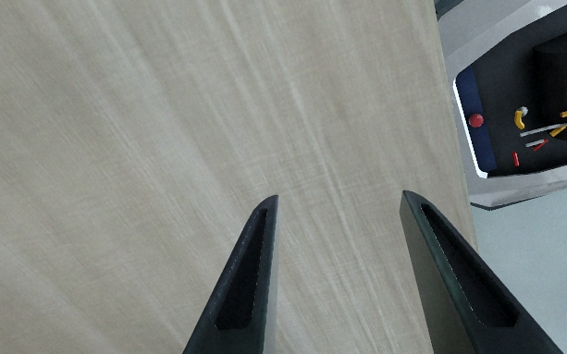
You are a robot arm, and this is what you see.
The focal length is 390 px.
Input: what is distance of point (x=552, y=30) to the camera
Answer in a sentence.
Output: Looking through the camera, point (x=552, y=30) is about 25.8 in away.
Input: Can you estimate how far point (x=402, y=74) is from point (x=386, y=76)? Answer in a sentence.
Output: Between point (x=386, y=76) and point (x=402, y=74), the distance is 0.3 in.
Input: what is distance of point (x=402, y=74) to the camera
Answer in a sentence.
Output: The camera is separated from point (x=402, y=74) by 6.6 in.
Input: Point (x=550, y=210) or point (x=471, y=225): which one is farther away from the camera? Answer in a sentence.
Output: Given point (x=550, y=210) and point (x=471, y=225), the farther one from the lens is point (x=550, y=210).
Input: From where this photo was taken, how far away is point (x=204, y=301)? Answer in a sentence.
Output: The distance from the camera to point (x=204, y=301) comes out to 10.1 in.
